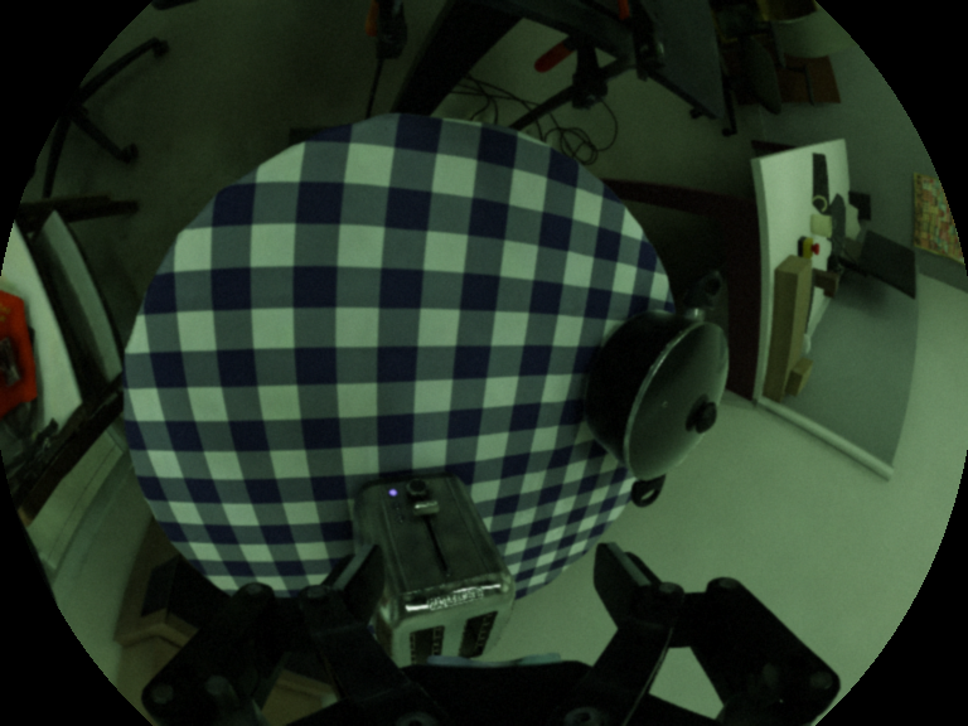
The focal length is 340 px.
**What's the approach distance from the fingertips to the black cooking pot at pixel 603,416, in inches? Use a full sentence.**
Moving straight along its axis, the tool tip reaches the level of the black cooking pot at pixel 603,416 after 11.6 in.

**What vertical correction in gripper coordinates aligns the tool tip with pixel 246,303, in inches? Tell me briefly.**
It's 5.8 in up.

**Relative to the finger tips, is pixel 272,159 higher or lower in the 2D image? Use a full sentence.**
In the 2D image, pixel 272,159 appears higher than the finger tips.

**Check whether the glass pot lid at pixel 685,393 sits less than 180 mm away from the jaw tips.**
No.

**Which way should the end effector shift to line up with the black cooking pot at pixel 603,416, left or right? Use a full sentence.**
The lateral correction needed for the black cooking pot at pixel 603,416 is to the right.

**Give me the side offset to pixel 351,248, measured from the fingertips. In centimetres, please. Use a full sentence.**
Compared with the fingertips, pixel 351,248 sits off to the side by 12.9 cm left.

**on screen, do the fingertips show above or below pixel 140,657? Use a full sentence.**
In the image, the fingertips are above pixel 140,657.

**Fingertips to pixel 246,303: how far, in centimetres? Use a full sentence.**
The Euclidean distance from the gripper fingertips to pixel 246,303 is 30.1 cm.

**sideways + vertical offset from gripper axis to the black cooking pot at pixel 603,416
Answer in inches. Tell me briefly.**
Move 6.1 in right and 1.1 in up.

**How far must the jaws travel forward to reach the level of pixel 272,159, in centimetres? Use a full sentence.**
Counting only the direction the gripper points, pixel 272,159 is ahead of the jaw tips by 8.5 cm.

